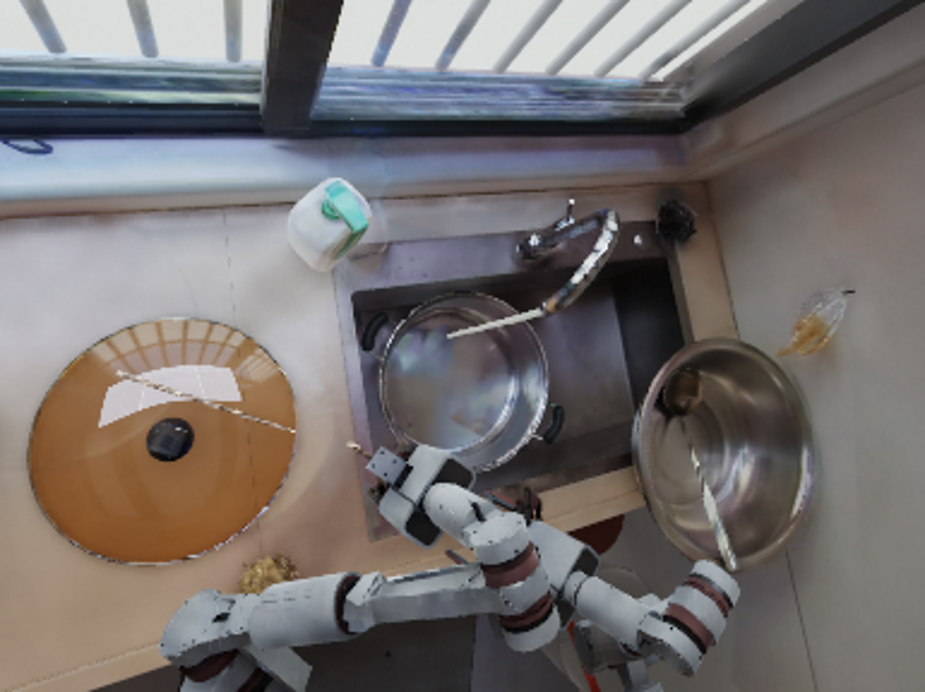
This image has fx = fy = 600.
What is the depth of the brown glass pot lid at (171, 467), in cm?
79.2
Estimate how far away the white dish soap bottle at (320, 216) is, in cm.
76.9
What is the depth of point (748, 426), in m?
1.17
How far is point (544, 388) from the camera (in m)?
1.14
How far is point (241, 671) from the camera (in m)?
0.58
